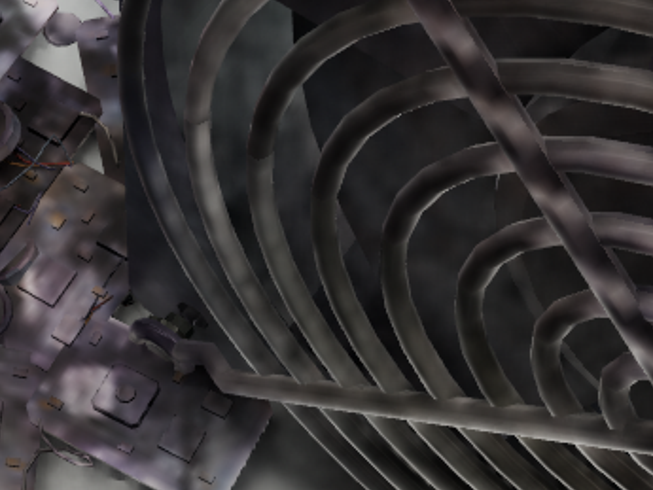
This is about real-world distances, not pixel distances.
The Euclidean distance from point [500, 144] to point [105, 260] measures 9.0 centimeters.
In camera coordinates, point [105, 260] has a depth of 19.1 centimeters.
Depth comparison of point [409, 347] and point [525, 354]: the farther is point [525, 354].
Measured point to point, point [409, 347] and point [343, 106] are 3.0 centimeters apart.
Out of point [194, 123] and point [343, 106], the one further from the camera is point [343, 106].
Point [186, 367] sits 18.4 centimeters from the camera.
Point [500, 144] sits 10.9 centimeters from the camera.
